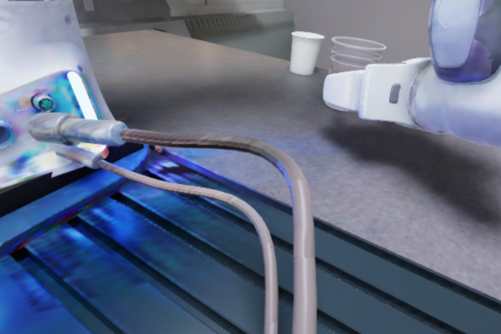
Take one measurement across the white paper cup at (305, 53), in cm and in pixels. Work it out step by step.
Real size ≈ 6.9 cm
Edge pixels: (291, 52), (318, 54)
Size in pixels = √((318 − 291)² + (54 − 52)²) = 27 px
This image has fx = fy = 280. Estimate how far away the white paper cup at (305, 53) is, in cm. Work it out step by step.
Distance = focal length × real size ÷ size in pixels = 280 × 6.9 ÷ 27 = 71.6 cm
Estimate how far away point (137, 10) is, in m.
1.360
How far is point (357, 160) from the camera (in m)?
0.394
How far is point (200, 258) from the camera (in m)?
0.237
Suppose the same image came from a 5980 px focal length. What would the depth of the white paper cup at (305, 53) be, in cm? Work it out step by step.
Distance = focal length × real size ÷ size in pixels = 5980 × 6.9 ÷ 27 = 1528.2 cm
